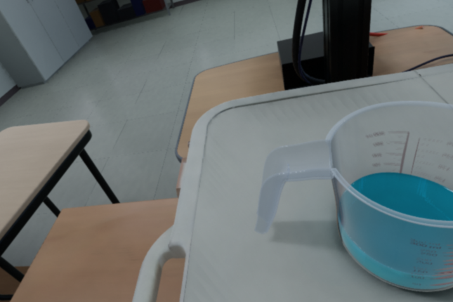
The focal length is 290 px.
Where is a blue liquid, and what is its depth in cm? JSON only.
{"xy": [408, 224], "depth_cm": 13.4}
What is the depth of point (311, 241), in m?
0.220
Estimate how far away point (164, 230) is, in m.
0.538
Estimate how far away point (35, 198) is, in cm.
80.3
